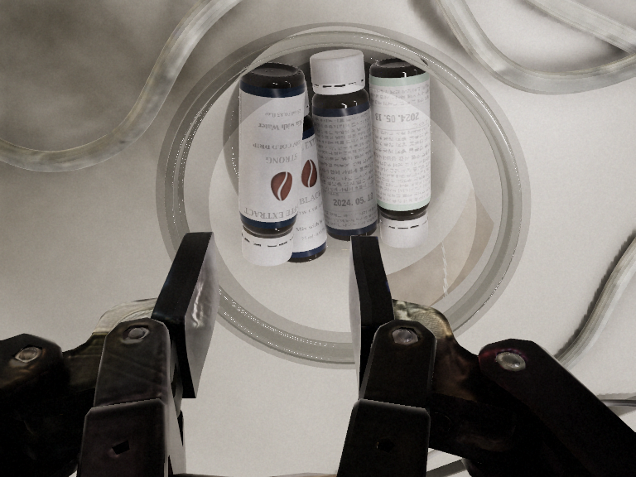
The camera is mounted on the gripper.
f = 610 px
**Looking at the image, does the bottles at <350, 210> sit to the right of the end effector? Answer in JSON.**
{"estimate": true}

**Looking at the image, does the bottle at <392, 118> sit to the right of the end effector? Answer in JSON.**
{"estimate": true}

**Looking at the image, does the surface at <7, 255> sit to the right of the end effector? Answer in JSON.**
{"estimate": false}

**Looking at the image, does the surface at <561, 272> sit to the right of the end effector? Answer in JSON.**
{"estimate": true}

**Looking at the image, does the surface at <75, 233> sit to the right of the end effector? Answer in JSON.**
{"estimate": false}

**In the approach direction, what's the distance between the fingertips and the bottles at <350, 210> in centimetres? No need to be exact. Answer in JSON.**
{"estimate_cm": 9}

